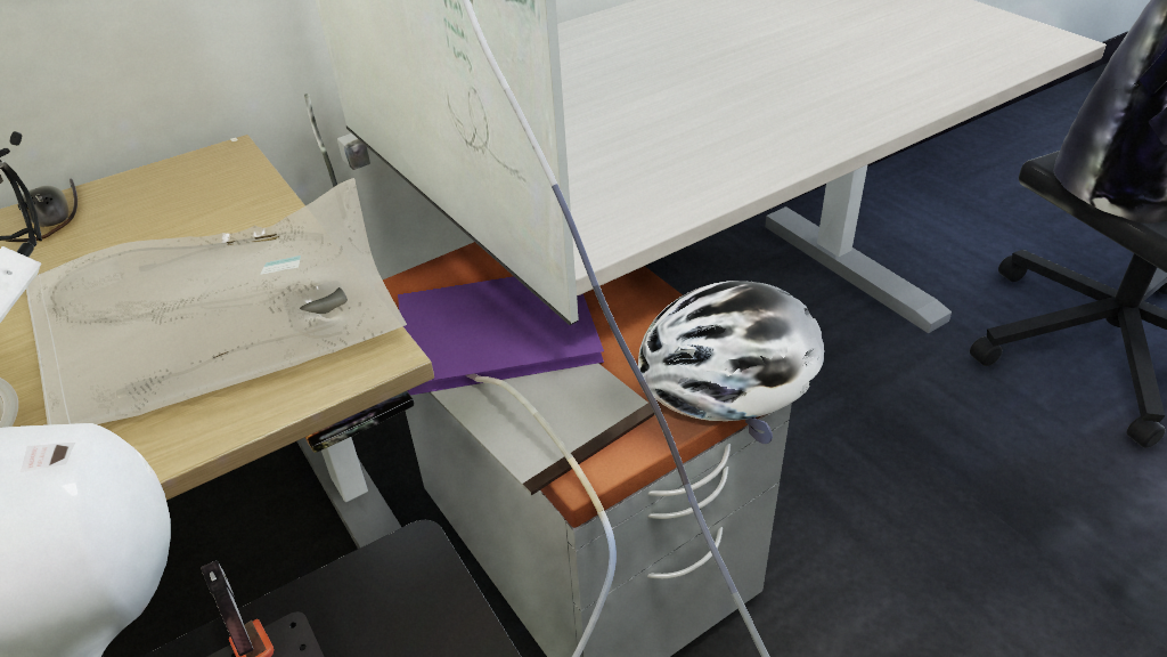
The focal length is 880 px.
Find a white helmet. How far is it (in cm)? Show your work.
Position in the image: (770, 358)
Opposite edges: (651, 322), (810, 380)
Apparent span = √((810 - 651)² + (380 - 322)²) = 169 px
True span ≈ 22.5 cm
Distance from the camera = focal length × true span / apparent span = 880 × 22.5 / 169 = 117.2 cm
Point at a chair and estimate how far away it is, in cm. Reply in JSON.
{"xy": [1036, 169], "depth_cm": 183.9}
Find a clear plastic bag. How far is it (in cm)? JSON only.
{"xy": [136, 359], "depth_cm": 106.6}
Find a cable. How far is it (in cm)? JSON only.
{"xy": [568, 454], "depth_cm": 110.0}
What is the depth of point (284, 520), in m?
1.79
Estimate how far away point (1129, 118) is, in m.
1.59
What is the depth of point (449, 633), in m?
0.77
